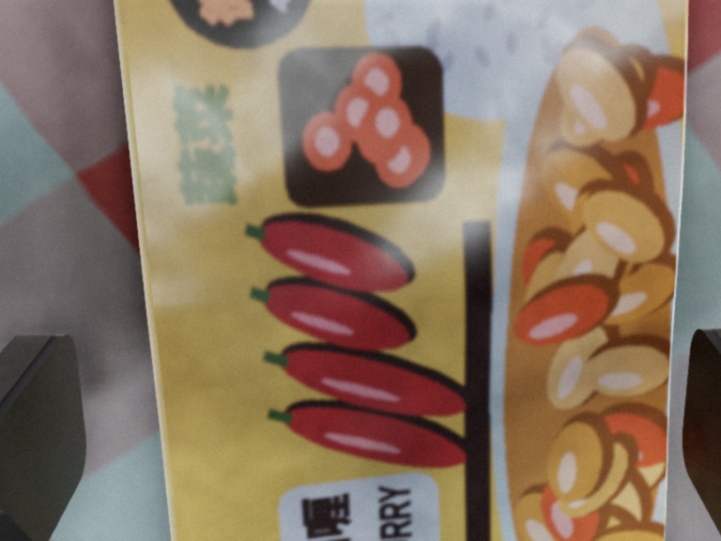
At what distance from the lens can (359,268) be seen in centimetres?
13.8

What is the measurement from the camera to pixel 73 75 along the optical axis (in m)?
0.149

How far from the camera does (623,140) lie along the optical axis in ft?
0.448

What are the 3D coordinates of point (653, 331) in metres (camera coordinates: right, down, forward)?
(0.042, 0.009, 0.148)

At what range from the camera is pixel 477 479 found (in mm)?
153

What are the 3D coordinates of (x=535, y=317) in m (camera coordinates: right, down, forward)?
(0.024, 0.006, 0.143)

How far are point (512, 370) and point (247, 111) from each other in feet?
0.169

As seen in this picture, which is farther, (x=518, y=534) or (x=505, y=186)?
(x=518, y=534)

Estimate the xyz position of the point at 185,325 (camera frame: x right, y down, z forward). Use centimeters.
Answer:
(-2.3, 0.7, 13.9)

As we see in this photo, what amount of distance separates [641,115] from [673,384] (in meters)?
0.058

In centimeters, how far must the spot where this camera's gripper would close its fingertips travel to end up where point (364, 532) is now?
2.4

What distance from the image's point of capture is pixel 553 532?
15.8cm

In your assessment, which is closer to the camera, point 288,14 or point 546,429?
point 288,14

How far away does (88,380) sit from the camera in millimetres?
164

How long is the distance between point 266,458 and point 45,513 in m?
0.031

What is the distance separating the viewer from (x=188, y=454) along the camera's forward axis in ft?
0.479

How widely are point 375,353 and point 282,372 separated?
0.043 feet

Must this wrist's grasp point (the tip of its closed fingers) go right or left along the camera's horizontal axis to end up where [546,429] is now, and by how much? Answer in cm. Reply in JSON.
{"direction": "right", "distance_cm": 2.4}

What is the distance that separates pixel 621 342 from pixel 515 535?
0.034 metres

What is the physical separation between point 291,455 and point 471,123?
0.173 ft

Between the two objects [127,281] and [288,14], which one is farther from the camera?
[127,281]

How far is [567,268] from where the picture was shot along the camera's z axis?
0.462 feet

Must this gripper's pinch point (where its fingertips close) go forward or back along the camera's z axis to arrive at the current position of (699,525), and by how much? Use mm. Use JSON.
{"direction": "forward", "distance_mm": 30}

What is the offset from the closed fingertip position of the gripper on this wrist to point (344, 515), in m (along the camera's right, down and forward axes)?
(-0.006, 0.020, 0.001)

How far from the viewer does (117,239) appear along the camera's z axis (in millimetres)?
157
